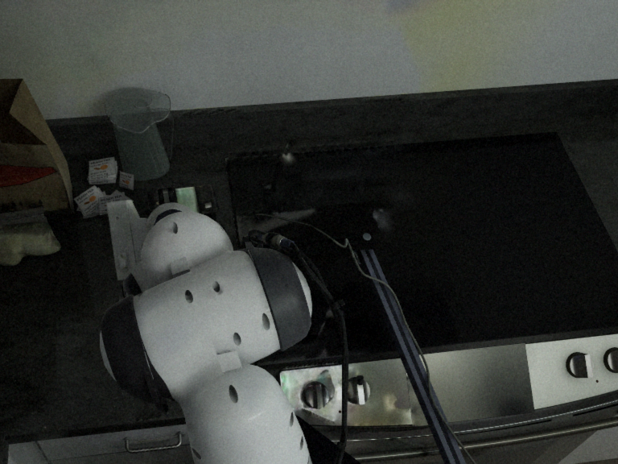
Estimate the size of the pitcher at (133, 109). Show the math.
True span ~ 13.2 cm
Endpoints: (104, 105), (168, 115)
Apparent span = sqrt((168 - 104)**2 + (115 - 105)**2) = 65 px
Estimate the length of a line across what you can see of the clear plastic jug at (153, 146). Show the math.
True span ~ 11.5 cm
Endpoints: (119, 154), (172, 142)
Apparent span = sqrt((172 - 119)**2 + (154 - 142)**2) = 54 px
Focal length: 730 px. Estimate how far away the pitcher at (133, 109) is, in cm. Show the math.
Depth = focal length * true span / apparent span = 730 * 13.2 / 65 = 148.2 cm
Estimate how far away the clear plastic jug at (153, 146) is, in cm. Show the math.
Depth = focal length * true span / apparent span = 730 * 11.5 / 54 = 155.5 cm
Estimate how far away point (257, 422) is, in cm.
64.7
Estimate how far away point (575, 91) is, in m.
1.687
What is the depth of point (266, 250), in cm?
74.4
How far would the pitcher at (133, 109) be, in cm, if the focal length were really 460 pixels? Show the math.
Depth = focal length * true span / apparent span = 460 * 13.2 / 65 = 93.4 cm
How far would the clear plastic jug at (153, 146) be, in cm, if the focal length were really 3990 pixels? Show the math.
Depth = focal length * true span / apparent span = 3990 * 11.5 / 54 = 849.7 cm
